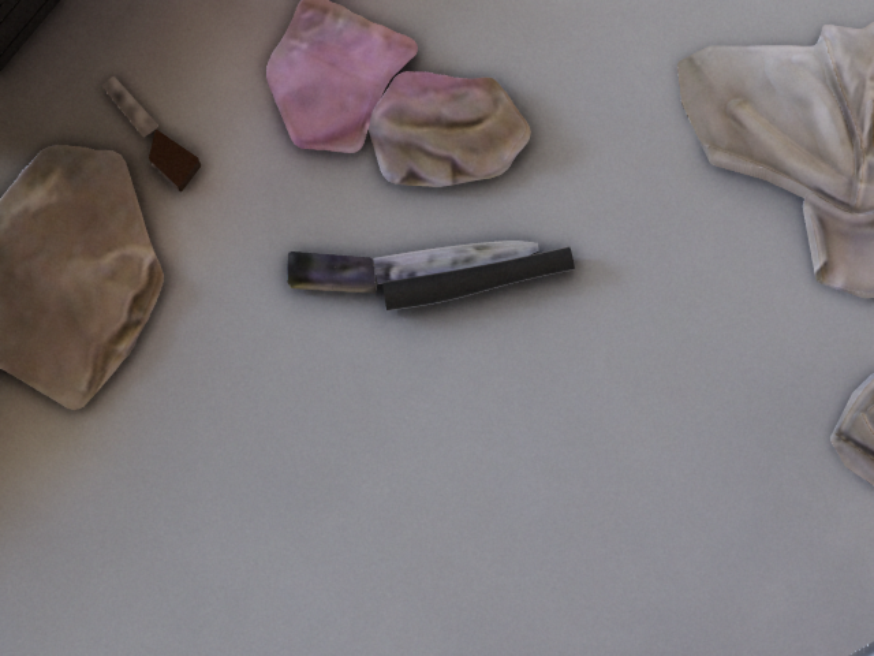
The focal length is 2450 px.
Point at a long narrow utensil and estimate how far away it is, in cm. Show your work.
Position in the image: (409, 267)
Edge pixels: (375, 271), (531, 245)
Size in the image = √((531 - 375)² + (271 - 245)²) = 158 px
Physical size ≈ 11.9 cm
Distance = focal length × physical size / size in the image = 2450 × 11.9 / 158 = 184.5 cm
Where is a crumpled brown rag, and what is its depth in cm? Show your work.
Position in the image: (79, 294)
Edge pixels: (81, 147), (81, 408)
Size in the image = 408 - 147 = 261 px
Physical size ≈ 20.7 cm
Distance = focal length × physical size / size in the image = 2450 × 20.7 / 261 = 194.3 cm
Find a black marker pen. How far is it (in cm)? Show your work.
Position in the image: (548, 260)
Edge pixels: (412, 292), (573, 261)
Size in the image = √((573 - 412)² + (292 - 261)²) = 164 px
Physical size ≈ 12.3 cm
Distance = focal length × physical size / size in the image = 2450 × 12.3 / 164 = 183.8 cm
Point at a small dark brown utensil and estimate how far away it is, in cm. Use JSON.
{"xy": [178, 175], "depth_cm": 188.3}
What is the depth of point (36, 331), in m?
1.852
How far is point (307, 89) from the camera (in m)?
1.902
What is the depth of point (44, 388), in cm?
184.0
